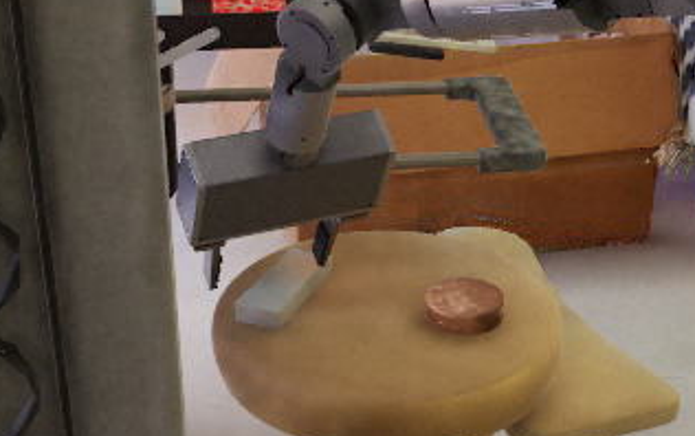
The rectangular box seen at <267, 300> nearer to the lens than the point at <119, 360>? Return a boolean. Answer: false
The round compact seen at <451, 313> nearer to the lens than the point at <229, 271>? Return a boolean. Answer: true
The stool seen at <291, 375> nearer to the lens than the point at <685, 245>? Return a boolean. Answer: true
The point at <660, 153> nearer to the lens than the point at <80, 131>? Return a boolean. Answer: false
the depth at the point at <553, 423>, in m? Answer: 1.34 m
Say the depth of the point at <392, 368>. Give it in m. Answer: 1.30 m
Estimate the true distance between the point at <685, 245> and the stool seen at <291, 375>. Give it in m. Answer: 1.18 m
Using depth, how far is the rectangular box seen at <267, 300> from the round compact seen at <451, 313>, in m? Answer: 0.17 m
